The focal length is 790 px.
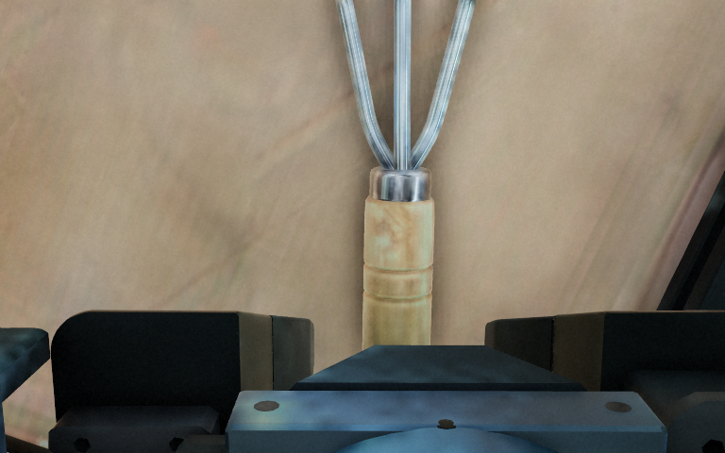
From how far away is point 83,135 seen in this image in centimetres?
19.5

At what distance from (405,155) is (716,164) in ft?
0.263

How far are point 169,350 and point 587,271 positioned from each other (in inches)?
4.76

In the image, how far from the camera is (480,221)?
0.200 m

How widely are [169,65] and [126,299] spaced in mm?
61

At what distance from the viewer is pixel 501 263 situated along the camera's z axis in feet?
0.664

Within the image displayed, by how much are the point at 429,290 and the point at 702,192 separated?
74 millimetres

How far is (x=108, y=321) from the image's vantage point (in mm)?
119

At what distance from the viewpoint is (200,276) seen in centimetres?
20.2

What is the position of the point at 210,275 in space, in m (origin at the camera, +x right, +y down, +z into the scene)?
(-0.039, 0.013, 0.202)

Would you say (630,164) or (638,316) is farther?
(630,164)

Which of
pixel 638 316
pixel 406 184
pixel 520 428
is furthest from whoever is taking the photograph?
pixel 406 184

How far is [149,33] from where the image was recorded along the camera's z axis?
0.624 feet

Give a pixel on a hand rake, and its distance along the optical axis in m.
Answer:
(396, 264), 0.184 m

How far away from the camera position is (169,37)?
0.190 meters

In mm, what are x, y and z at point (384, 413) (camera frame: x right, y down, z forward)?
(2, 21, 88)

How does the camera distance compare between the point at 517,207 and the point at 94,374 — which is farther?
the point at 517,207

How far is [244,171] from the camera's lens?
0.646ft
